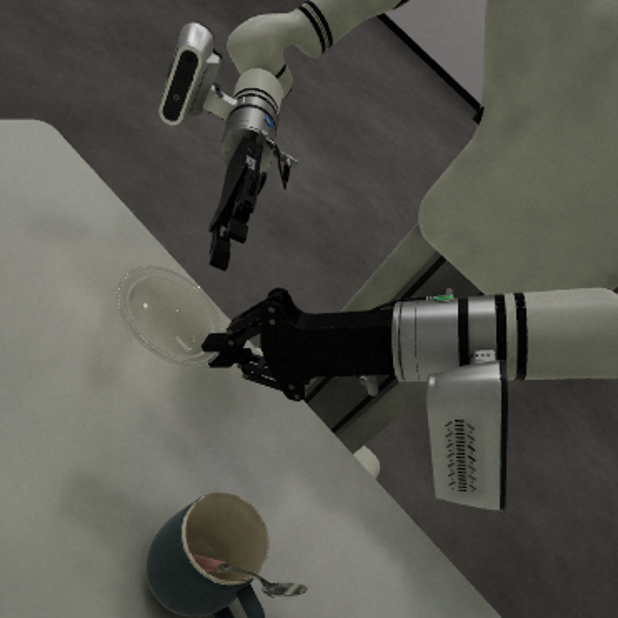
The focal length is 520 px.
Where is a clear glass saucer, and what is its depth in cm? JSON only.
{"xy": [172, 315], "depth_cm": 42.8}
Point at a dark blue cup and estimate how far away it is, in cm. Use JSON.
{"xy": [234, 542], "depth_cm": 49.5}
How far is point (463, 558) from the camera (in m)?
1.788
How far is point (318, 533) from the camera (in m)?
0.589
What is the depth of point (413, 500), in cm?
182.6
